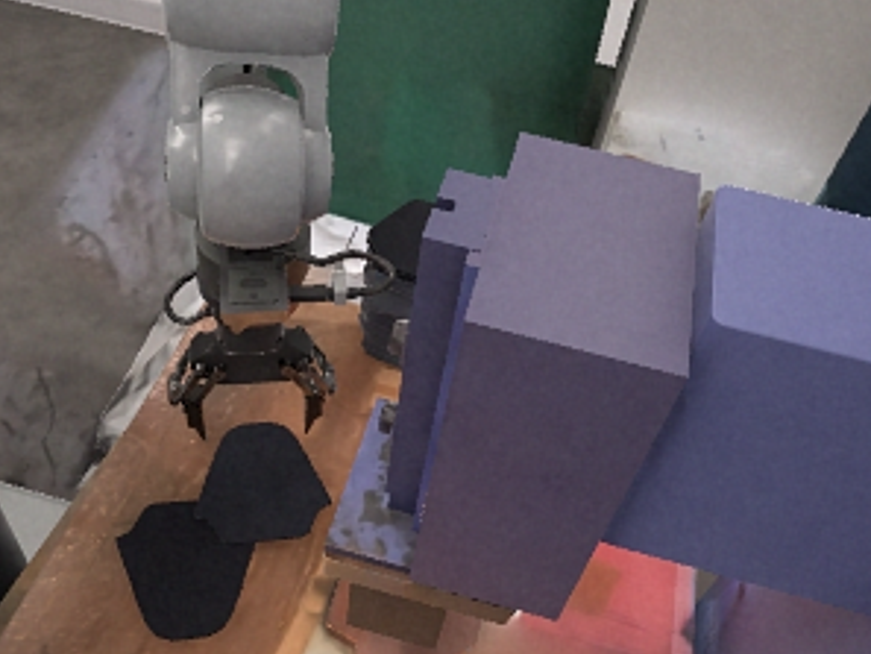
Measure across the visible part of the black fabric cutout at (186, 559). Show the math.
Physical span ≈ 8.6 cm
Edges: (143, 615), (212, 528)
Span in the image = √((212 - 143)² + (615 - 528)²) = 111 px
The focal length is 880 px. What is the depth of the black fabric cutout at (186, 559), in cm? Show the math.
Depth = focal length · physical span / span in the image = 880 · 8.6 / 111 = 68.2 cm
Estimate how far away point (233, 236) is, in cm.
51.8
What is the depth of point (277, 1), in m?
0.477
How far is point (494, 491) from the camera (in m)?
0.426
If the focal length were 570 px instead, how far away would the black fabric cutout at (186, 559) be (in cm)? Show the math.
Depth = focal length · physical span / span in the image = 570 · 8.6 / 111 = 44.2 cm
